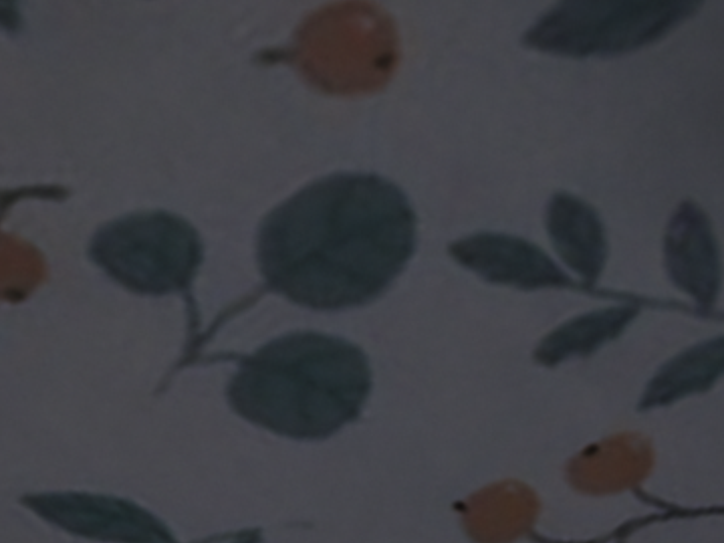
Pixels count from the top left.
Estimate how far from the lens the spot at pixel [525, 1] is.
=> about 11.5 in
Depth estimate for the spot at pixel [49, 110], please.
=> about 12.1 in
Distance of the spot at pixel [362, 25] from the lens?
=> about 11.7 in
